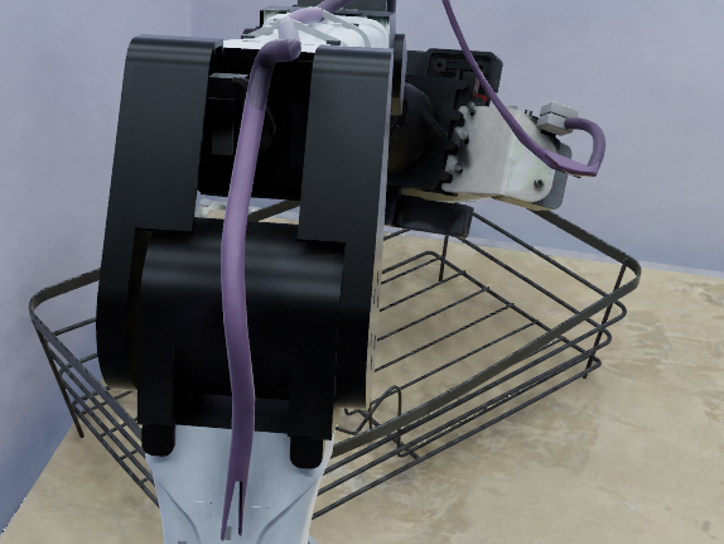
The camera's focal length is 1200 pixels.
- So how far away from us is the black wire dish rack near 479,380 in this picture, in inches? Just the number.
= 31.8
- What is the Euclidean distance between the surface at 599,458 and the black wire dish rack near 479,380, in inches? Just the number.
= 6.0
- The surface at 493,202 — depth, in inches? Just the number.
= 45.7
- the depth at the surface at 35,443, in inches? Just the number.
= 36.5
- which of the surface at 599,458 and the surface at 712,319 does the camera see from farther away
= surface at 712,319
